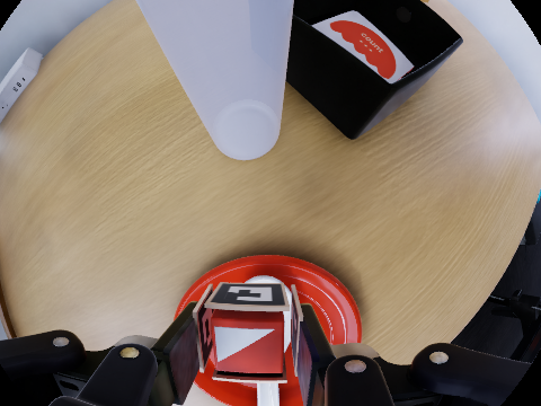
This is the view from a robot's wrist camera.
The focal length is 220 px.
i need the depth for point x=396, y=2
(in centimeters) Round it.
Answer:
13 cm
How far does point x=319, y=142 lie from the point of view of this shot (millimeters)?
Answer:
157 mm
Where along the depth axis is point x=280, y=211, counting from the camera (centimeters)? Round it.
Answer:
15 cm
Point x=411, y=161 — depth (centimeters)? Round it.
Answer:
16 cm
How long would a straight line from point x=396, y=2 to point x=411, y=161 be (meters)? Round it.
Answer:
0.19 m
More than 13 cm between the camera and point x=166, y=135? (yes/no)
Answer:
yes
